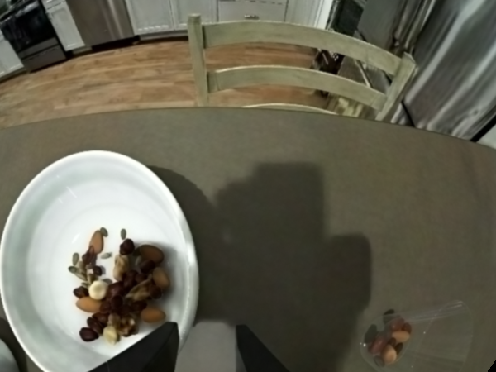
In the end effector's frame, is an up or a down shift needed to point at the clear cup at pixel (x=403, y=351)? down
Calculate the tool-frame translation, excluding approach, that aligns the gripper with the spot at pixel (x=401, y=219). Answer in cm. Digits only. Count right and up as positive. [19.5, 1.4]
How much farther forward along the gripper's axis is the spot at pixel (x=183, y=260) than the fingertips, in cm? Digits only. 6.9
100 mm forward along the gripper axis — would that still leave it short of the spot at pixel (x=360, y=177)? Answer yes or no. yes
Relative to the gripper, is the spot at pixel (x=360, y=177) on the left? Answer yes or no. no
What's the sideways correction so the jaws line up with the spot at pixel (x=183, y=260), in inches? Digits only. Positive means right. -0.8
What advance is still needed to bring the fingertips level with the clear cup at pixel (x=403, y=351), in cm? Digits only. 0.5
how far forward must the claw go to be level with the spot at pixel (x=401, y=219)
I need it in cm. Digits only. 11.5
